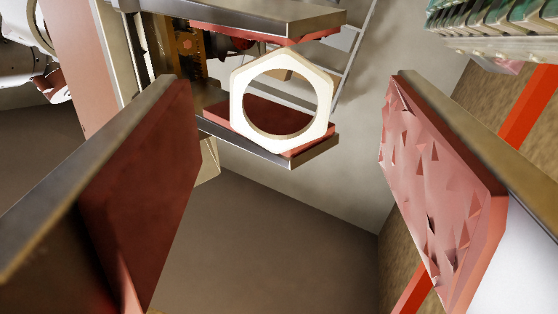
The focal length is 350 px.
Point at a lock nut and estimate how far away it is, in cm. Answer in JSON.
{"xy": [312, 71], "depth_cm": 8.4}
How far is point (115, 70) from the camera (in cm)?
14.0
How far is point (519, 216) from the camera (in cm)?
3.6
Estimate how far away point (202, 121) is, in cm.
12.4
